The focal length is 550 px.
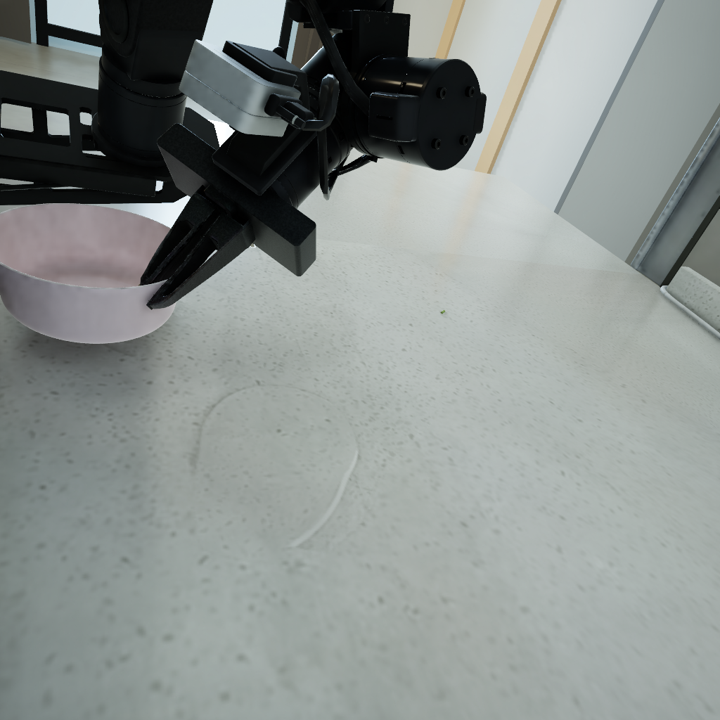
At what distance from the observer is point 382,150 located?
0.324 m

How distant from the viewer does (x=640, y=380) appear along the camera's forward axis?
0.531 m

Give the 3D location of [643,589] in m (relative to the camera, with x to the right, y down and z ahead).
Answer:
(0.163, 0.132, 0.316)

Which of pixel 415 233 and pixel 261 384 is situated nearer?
pixel 261 384

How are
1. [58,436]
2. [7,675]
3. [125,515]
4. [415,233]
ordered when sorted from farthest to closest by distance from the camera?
[415,233]
[58,436]
[125,515]
[7,675]

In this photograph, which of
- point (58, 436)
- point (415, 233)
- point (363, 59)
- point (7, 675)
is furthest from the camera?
point (415, 233)

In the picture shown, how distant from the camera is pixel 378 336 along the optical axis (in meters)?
0.464

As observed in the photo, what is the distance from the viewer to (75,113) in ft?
1.842

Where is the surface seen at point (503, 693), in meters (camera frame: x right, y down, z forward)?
(0.064, 0.149, 0.244)

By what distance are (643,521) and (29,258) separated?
44.2 cm

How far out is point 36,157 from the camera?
1.664 ft

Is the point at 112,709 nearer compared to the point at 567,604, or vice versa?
the point at 112,709

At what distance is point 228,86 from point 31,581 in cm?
23.0

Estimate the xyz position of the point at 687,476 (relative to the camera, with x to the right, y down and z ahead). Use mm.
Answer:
(251, 89, 421)

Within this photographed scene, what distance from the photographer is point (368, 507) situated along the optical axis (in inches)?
12.20

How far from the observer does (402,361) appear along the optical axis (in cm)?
44.2

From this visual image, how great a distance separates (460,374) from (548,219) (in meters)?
0.584

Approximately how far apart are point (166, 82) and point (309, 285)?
228 mm

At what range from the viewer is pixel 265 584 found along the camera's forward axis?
255 millimetres

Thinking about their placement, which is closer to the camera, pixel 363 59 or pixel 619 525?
pixel 363 59

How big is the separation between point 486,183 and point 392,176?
225mm

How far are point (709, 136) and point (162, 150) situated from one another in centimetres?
72.3

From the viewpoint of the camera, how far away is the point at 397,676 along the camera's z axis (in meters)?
0.238
